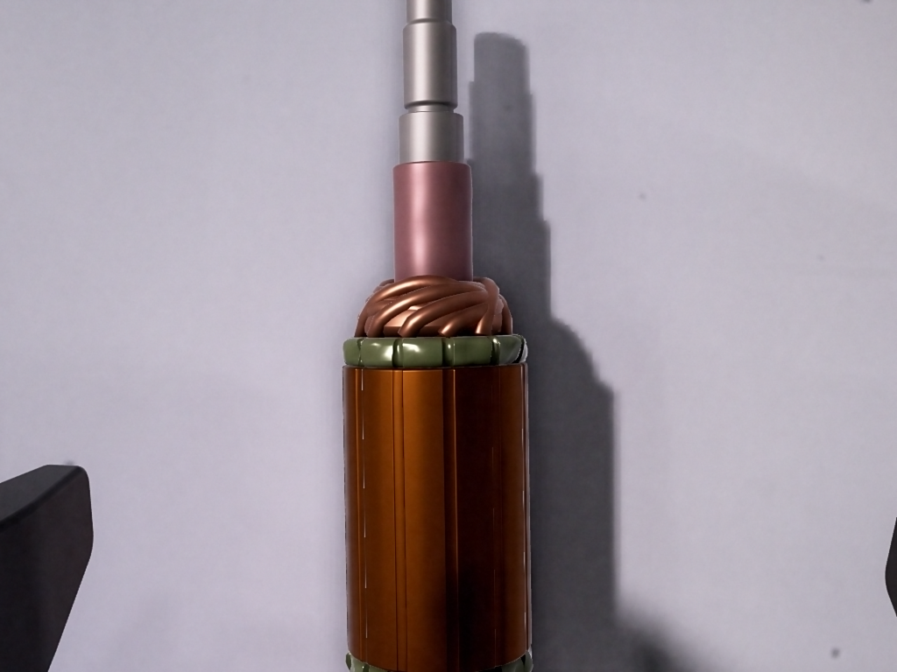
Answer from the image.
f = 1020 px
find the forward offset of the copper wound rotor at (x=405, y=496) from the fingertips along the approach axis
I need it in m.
0.047 m or so.
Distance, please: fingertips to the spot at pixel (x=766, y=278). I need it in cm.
Around 10.5 cm, I'd say.
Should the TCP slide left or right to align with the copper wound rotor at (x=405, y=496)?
Left.
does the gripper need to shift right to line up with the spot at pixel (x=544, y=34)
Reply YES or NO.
YES
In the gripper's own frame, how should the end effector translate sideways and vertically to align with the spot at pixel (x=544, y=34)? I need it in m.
To center the spot at pixel (x=544, y=34) on the tool axis, the gripper moves 0.013 m to the right and 0.047 m up.
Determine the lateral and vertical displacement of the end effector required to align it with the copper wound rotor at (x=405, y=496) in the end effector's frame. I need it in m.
You'd move 0.012 m to the left and 0.021 m down.
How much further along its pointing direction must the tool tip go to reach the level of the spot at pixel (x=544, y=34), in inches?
About 4.1 in, forward only.
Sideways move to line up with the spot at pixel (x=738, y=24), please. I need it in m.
Just about 0.050 m to the right.
